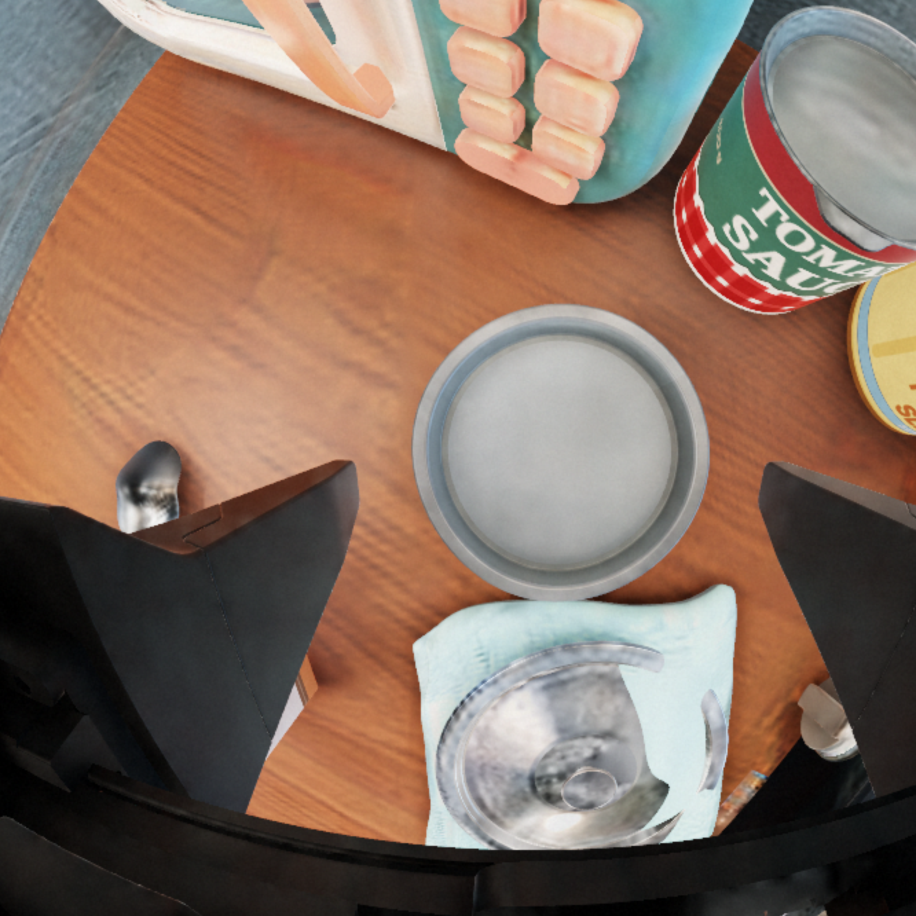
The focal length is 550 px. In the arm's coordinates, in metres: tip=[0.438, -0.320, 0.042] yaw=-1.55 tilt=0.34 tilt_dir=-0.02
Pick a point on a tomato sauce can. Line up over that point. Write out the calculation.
Tomato sauce can: at (850, 134)
Spot straight below the gripper: (559, 481)
Gap right in the image ≈ 0.068 m
Gap up in the image ≈ 0.080 m
Image right, in the arm's axes = (cos(yaw), sin(yaw)) = (cos(-1.55), sin(-1.55)) = (0.021, -1.000)
Image up, in the arm's axes = (-sin(yaw), cos(yaw)) = (1.000, 0.021)
Move = gap right × image right + gap up × image up = 0.068 × (0.021, -1.000) + 0.080 × (1.000, 0.021) = (0.081, -0.066) m
New position = tip + move = (0.438, -0.320) + (0.081, -0.066) = (0.519, -0.386) m
Length of the move = √(0.081² + (-0.066)²) = 0.104 m
Lined up before the move (within 0.02 m)? 0.104 ≥ 0.02, so no
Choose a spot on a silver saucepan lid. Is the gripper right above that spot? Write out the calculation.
Silver saucepan lid: at (556, 788)
Spot straight below the gripper: (559, 481)
Gap right in the image ≈ 0.006 m
Gap up in the image ≈ -0.110 m
Image right, in the arm's axes = (cos(yaw), sin(yaw)) = (cos(-1.55), sin(-1.55)) = (0.021, -1.000)
Image up, in the arm's axes = (-sin(yaw), cos(yaw)) = (1.000, 0.021)
Move = gap right × image right + gap up × image up = 0.006 × (0.021, -1.000) + (-0.110) × (1.000, 0.021) = (-0.110, -0.008) m
New position = tip + move = (0.438, -0.320) + (-0.110, -0.008) = (0.328, -0.328) m
Length of the move = √((-0.110)² + (-0.008)²) = 0.110 m
Lined up (within 0.02 m)? 0.110 ≥ 0.02, so no
